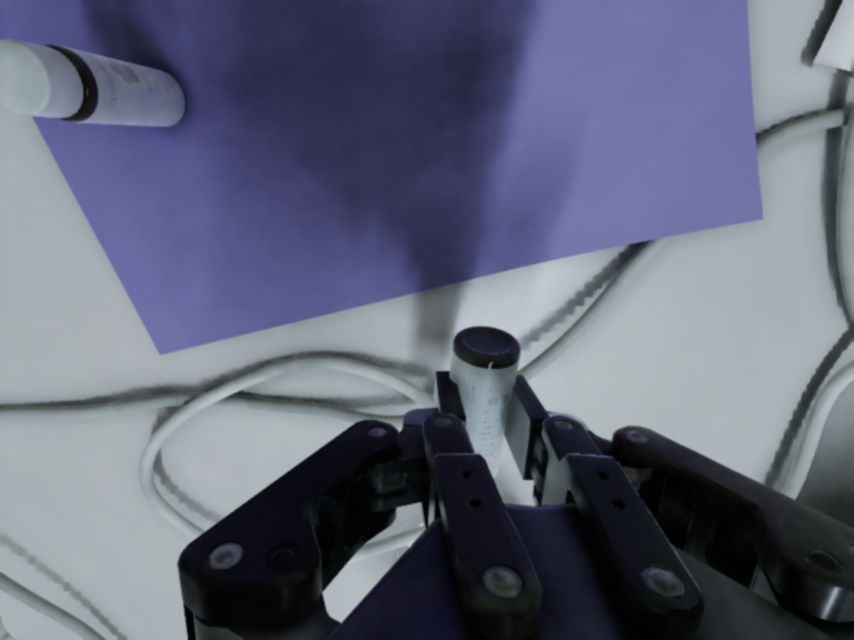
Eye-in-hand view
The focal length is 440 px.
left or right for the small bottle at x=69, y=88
Left.

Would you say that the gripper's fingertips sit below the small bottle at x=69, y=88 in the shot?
Yes.

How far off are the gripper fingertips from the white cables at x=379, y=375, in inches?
~3.5 inches.

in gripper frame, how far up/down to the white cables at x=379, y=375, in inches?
Down by 0.9 inches.

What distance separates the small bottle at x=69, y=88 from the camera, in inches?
~5.6 inches.

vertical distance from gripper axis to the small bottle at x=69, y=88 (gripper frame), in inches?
Up by 4.3 inches.

